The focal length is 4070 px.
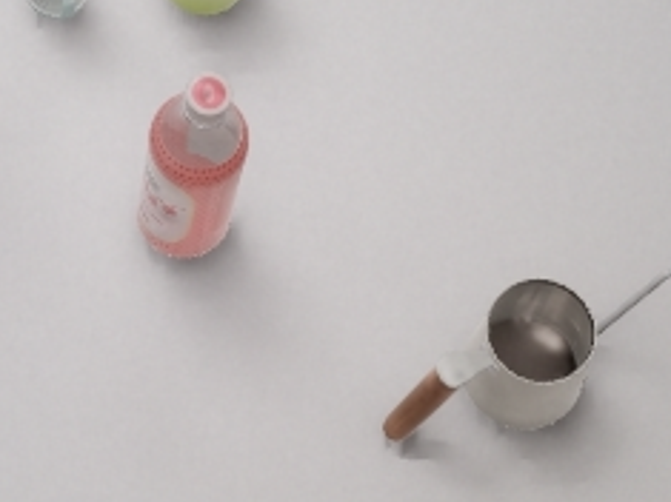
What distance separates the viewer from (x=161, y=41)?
108.11 inches

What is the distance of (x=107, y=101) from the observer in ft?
8.946

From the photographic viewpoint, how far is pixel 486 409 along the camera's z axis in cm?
266.8

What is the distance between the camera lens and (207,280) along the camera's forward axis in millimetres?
2692

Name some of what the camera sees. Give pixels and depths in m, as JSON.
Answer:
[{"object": "red bottle", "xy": [178, 149], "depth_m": 2.544}, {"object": "white cylindrical container", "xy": [541, 318], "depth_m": 2.702}]

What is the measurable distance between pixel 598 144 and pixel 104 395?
38.1 cm

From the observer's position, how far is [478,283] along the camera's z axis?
2.713m

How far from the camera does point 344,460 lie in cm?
266.1

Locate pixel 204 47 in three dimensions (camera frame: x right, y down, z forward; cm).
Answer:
(-8.9, -13.8, 274.8)

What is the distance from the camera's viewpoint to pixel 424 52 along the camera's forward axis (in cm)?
276.5

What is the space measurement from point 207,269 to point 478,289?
181mm

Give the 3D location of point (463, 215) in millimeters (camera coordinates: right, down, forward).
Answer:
(86, -24, 2728)

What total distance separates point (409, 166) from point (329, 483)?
230mm

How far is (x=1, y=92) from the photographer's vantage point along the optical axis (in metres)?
2.720
